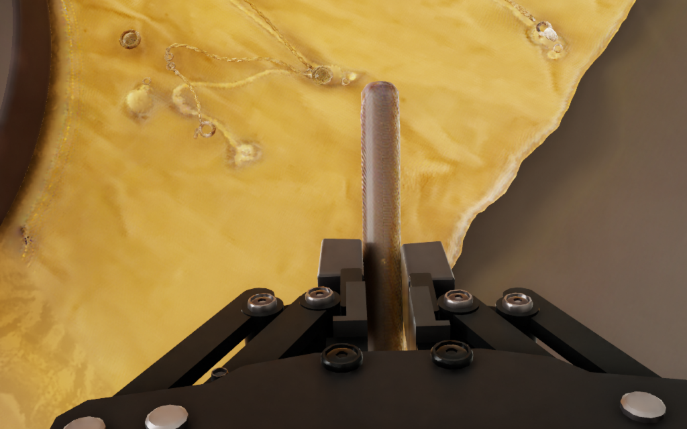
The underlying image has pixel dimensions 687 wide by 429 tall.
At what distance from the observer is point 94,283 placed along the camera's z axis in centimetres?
20.8

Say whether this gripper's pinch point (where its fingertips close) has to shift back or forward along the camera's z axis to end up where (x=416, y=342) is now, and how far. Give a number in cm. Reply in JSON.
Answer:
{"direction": "back", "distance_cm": 3.9}

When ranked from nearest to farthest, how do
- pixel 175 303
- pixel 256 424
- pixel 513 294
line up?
1. pixel 256 424
2. pixel 513 294
3. pixel 175 303

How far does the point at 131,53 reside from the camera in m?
0.228

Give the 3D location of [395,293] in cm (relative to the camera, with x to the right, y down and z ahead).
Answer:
(1.1, 1.6, 15.6)

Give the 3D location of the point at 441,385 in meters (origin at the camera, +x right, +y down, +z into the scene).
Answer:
(0.013, 0.023, 0.102)

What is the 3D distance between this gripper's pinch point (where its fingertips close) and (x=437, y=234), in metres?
0.050

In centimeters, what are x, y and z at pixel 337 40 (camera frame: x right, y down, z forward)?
(-0.2, -5.2, 22.8)

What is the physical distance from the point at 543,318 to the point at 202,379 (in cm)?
10.7

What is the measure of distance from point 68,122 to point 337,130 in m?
0.079

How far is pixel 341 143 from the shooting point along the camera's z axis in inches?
8.56

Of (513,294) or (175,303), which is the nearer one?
(513,294)

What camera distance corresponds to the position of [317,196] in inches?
8.47

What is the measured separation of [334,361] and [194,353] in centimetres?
2.3

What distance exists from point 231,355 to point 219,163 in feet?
0.180

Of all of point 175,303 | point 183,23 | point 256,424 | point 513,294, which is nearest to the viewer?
point 256,424

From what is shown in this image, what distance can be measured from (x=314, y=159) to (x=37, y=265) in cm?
8.2

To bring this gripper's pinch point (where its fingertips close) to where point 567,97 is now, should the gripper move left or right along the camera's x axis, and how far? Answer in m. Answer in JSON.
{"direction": "right", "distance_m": 0.057}

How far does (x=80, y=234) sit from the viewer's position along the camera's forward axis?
21.3 centimetres

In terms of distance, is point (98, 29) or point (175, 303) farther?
point (98, 29)

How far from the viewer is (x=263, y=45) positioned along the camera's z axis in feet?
0.743

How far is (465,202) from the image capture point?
212 millimetres

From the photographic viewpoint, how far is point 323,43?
0.228m

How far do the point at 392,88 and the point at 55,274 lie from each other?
0.361 ft

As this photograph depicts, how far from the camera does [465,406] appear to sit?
0.098 meters

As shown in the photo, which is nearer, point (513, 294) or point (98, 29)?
point (513, 294)

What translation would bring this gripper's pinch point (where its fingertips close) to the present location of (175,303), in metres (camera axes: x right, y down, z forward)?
(-0.054, 0.013, 0.043)
